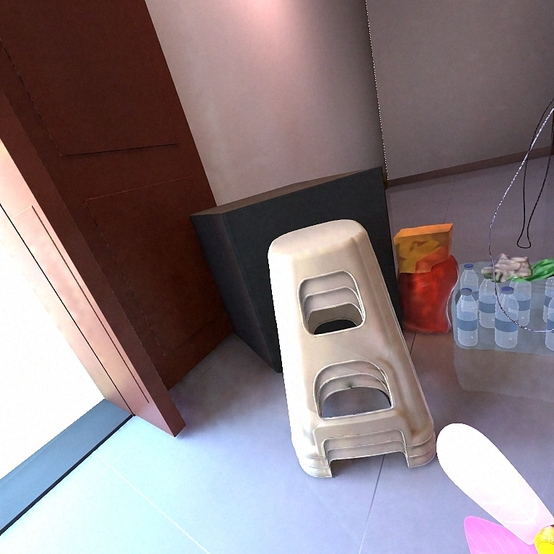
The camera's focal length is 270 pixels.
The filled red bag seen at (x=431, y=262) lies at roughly eight hundred fifty-four millimetres from the camera.
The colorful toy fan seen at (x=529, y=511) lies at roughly three hundred twelve millimetres from the camera.
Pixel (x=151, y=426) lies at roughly nine hundred fifty-four millimetres from the camera.
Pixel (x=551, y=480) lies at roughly five hundred thirty millimetres from the camera.
